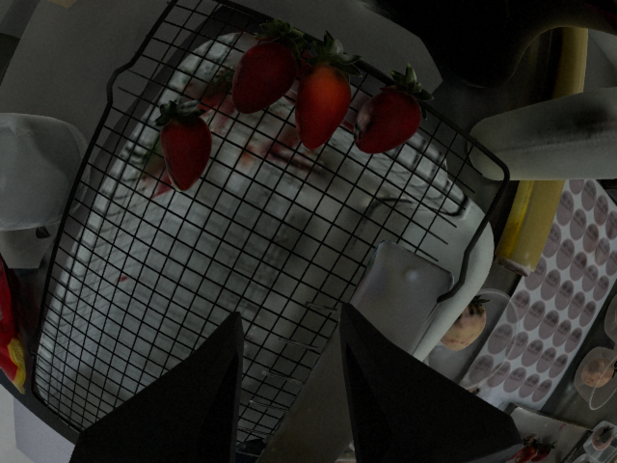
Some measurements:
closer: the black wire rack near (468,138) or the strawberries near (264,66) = The strawberries.
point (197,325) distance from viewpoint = 26.3 cm.
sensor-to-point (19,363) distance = 22.7 cm.
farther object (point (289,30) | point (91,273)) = Point (91,273).
